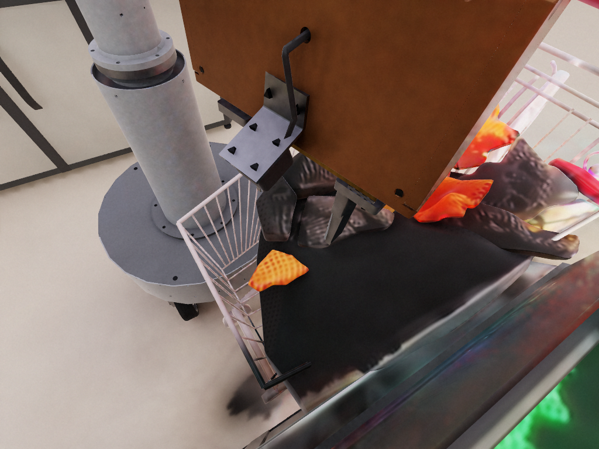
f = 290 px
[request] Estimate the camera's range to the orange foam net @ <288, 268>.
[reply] 37.7 cm
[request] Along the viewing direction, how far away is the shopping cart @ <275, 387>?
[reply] 78.2 cm
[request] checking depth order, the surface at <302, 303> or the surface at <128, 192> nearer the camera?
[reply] The surface at <302, 303>
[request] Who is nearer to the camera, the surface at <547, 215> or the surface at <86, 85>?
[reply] The surface at <547, 215>
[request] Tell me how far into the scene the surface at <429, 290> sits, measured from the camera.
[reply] 34.0 cm
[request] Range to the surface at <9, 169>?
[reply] 117.3 cm
